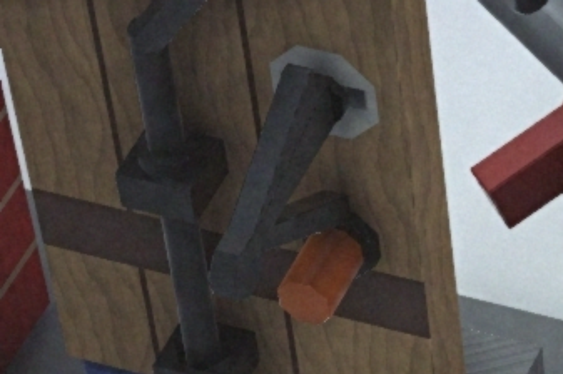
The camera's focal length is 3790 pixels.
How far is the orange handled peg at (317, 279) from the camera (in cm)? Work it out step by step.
True size ~ 2.1 cm
Endpoints: (294, 318), (345, 233)
Size in pixels = sqrt((345 - 294)**2 + (318 - 233)**2) = 99 px
Depth = focal length * true size / size in pixels = 3790 * 2.1 / 99 = 80.4 cm
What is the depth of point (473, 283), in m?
0.939
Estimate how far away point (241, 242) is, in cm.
76.3
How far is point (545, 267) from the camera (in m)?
0.942
